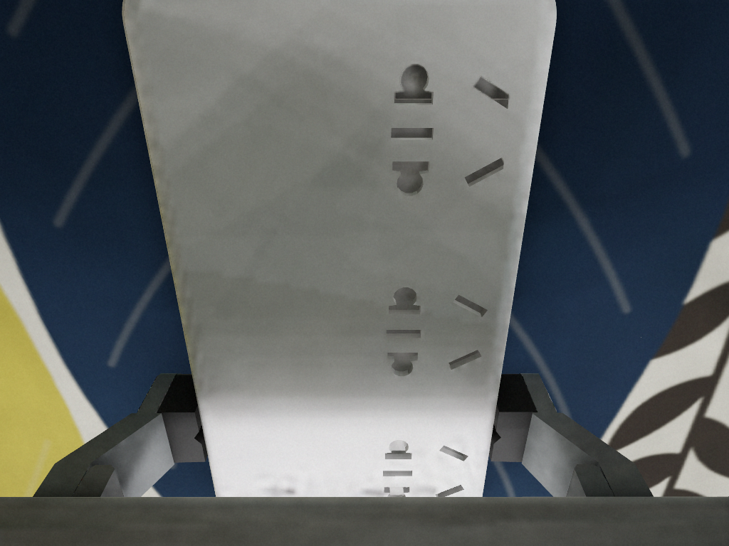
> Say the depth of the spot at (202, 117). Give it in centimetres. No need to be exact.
9 centimetres.
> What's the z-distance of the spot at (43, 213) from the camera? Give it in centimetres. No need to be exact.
Looks like 15 centimetres.
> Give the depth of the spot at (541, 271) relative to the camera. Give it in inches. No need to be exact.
The camera is 6 inches from the spot at (541, 271).
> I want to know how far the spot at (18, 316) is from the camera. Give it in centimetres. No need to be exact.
It's about 16 centimetres away.
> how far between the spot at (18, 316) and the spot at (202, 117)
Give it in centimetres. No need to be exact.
Best guess: 11 centimetres.
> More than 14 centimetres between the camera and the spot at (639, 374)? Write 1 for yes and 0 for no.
1
